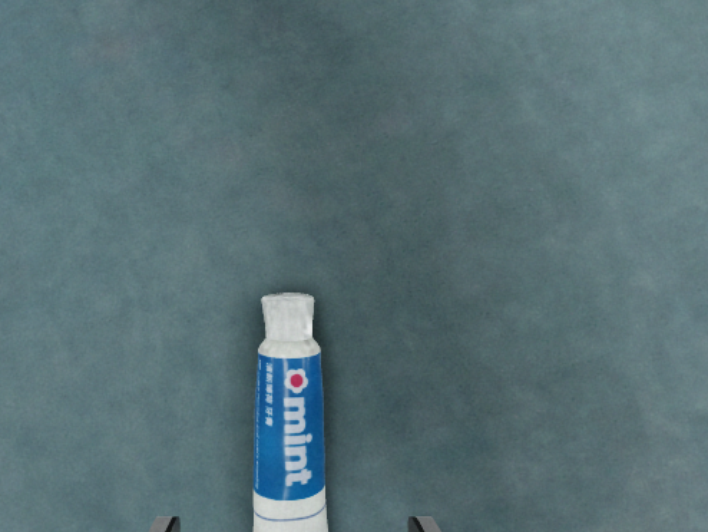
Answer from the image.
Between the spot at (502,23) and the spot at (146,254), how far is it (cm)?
Roughly 29.0 centimetres
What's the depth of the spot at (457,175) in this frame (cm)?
Roughly 25.8 centimetres
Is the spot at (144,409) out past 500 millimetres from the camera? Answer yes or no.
No
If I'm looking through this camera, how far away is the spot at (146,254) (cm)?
Roughly 21.4 centimetres
